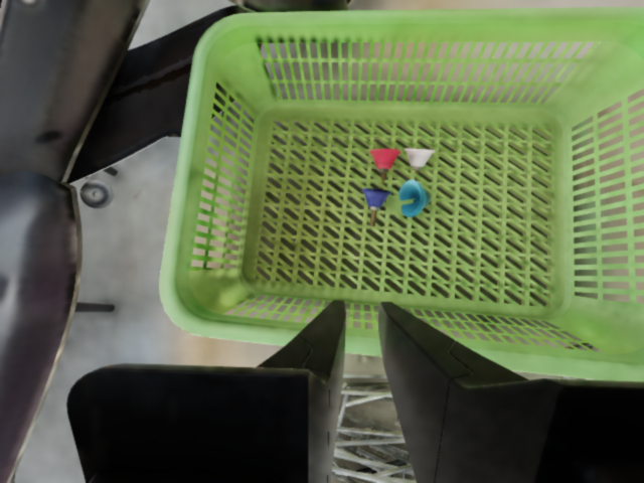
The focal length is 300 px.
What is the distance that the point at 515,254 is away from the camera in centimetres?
20.8

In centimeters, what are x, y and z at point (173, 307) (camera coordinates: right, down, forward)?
(-8.1, 3.6, 16.2)

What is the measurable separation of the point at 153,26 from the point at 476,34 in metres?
0.30

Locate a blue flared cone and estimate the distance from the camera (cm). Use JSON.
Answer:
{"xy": [378, 196], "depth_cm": 21.2}

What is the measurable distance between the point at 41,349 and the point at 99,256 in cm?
11.0

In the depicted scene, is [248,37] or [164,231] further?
[164,231]

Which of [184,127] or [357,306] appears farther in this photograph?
[357,306]

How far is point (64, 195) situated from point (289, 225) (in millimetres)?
141

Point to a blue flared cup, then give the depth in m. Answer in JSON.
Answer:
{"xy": [421, 202], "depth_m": 0.201}

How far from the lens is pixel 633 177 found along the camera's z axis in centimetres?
16.7

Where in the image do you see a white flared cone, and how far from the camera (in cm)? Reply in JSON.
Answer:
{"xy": [415, 156], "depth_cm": 21.5}

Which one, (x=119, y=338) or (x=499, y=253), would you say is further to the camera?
(x=119, y=338)

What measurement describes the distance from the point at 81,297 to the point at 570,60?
1.272 feet

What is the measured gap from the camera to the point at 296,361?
0.197 ft

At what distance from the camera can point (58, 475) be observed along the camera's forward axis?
219mm

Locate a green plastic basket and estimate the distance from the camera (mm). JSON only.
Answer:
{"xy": [205, 309], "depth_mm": 171}

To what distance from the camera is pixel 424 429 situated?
0.217 feet

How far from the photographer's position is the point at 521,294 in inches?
8.19

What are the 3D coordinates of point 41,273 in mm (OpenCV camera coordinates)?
(-154, 17, 164)

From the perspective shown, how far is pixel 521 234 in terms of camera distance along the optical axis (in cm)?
21.8

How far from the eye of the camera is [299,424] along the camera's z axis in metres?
0.04
